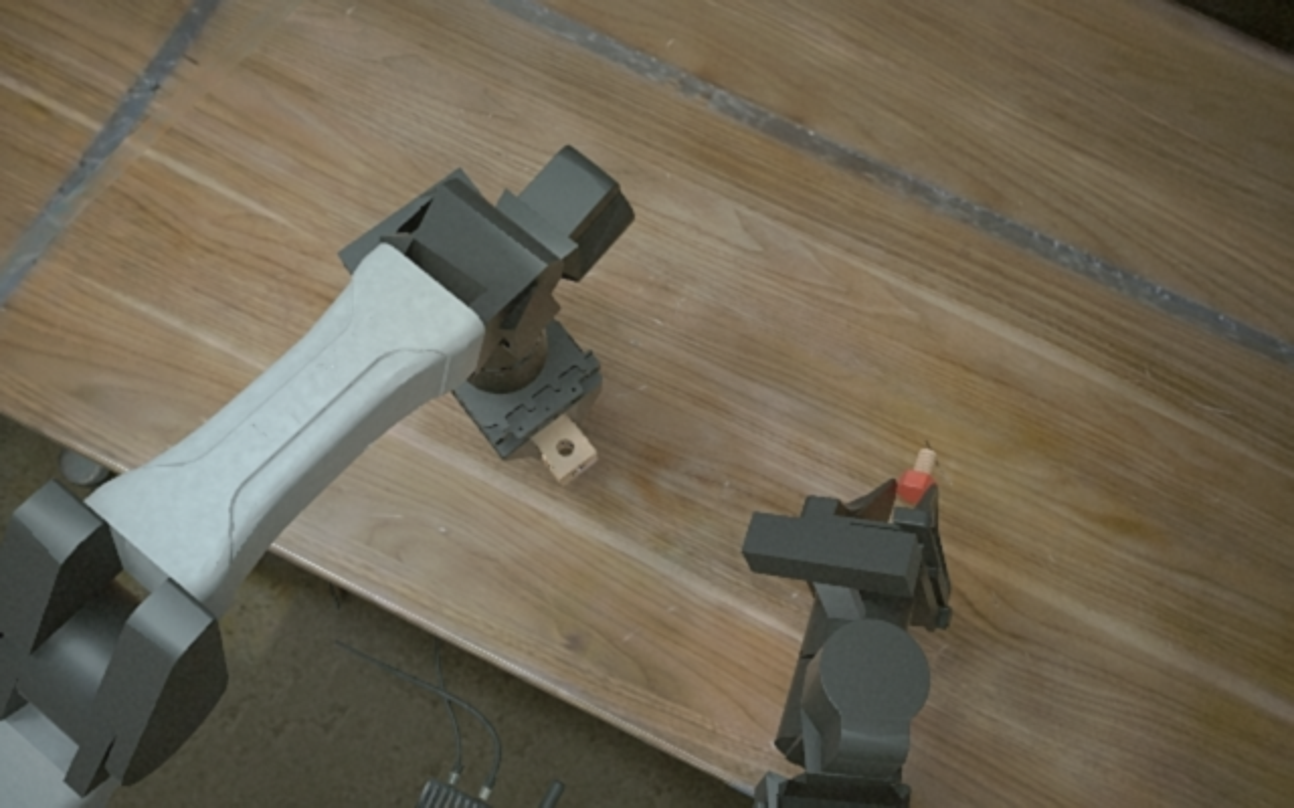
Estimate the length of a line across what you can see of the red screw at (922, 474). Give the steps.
Real size ≈ 3.5 cm
Edge pixels: (903, 498), (936, 458)
Size in pixels = sqrt((936 - 903)^2 + (498 - 458)^2) = 52 px
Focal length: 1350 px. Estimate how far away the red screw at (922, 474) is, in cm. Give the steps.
Depth = focal length * real size / size in pixels = 1350 * 3.5 / 52 = 90.9 cm
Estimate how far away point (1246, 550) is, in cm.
100.2
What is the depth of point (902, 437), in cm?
100.3
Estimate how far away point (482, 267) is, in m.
0.639
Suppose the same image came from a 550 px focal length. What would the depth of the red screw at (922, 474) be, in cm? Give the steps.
Depth = focal length * real size / size in pixels = 550 * 3.5 / 52 = 37.0 cm
